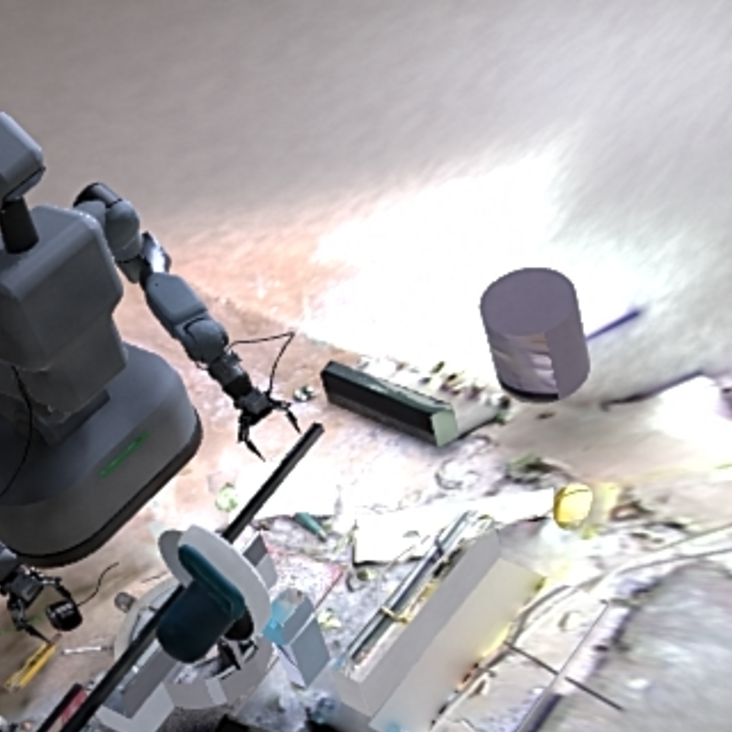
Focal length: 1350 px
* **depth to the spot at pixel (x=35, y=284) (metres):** 2.7
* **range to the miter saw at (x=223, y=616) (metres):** 2.4
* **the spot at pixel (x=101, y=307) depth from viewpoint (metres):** 2.8
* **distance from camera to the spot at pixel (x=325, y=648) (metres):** 2.7
